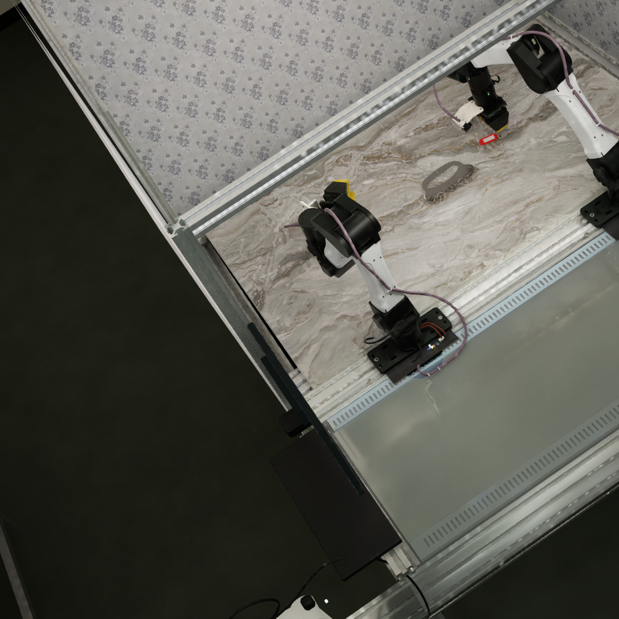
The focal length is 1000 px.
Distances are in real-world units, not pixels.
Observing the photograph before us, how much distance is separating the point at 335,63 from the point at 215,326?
3.924 ft

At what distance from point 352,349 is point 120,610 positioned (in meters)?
1.27

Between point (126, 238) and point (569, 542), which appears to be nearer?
point (569, 542)

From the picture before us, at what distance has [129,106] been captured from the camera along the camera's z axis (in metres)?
2.49

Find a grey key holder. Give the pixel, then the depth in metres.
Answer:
(440, 189), 2.539 metres

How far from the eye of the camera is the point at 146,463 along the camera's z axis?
3.32 m

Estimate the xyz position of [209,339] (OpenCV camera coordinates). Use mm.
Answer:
(-355, 105, 3544)

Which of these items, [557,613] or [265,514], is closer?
[557,613]

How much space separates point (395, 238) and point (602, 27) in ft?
2.65

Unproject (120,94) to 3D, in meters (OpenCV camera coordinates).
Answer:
(-0.464, -0.526, 2.454)

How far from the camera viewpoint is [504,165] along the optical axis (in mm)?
2525

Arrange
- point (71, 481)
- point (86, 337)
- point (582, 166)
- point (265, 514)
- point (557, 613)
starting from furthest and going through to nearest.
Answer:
point (86, 337) → point (71, 481) → point (265, 514) → point (557, 613) → point (582, 166)

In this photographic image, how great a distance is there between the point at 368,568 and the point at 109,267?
1678mm

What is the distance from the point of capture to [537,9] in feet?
4.84

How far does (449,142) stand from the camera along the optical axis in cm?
262.8

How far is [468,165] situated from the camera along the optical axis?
2.56 m

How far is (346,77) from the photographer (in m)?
2.76

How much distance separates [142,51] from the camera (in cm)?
240.8
